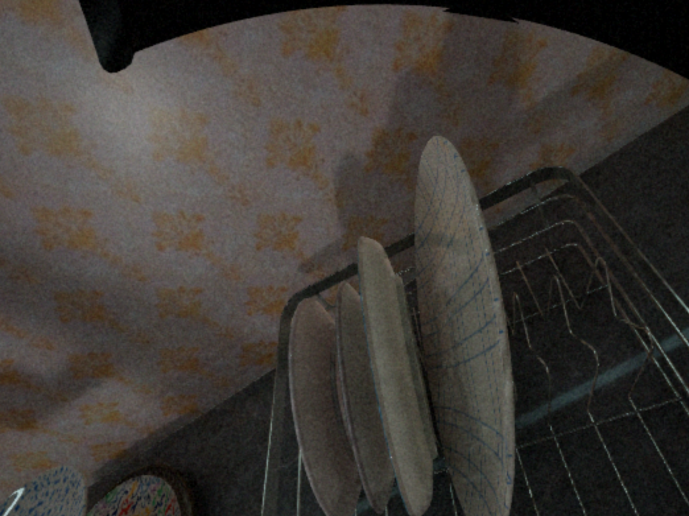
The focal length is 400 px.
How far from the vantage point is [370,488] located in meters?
0.240

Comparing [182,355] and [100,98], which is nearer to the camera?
[100,98]

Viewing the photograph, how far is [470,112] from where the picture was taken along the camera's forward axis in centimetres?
39.8

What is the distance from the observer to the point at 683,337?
221 millimetres

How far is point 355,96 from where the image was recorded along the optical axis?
1.231 ft

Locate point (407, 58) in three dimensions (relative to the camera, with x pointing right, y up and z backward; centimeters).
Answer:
(5.7, 16.9, -36.3)

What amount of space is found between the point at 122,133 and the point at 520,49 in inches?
13.89

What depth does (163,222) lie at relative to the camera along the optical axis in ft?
1.363

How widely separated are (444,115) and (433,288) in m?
0.170

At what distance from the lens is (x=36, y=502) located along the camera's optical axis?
418 millimetres

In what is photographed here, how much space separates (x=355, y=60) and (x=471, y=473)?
33.7cm

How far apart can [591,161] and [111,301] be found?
0.557m

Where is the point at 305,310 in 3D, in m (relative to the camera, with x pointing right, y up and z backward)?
(-0.028, -0.043, -0.313)

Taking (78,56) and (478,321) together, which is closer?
(478,321)

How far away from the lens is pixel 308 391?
0.857 ft

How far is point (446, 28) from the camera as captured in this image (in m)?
0.354

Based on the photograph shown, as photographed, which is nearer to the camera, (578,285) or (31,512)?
(578,285)
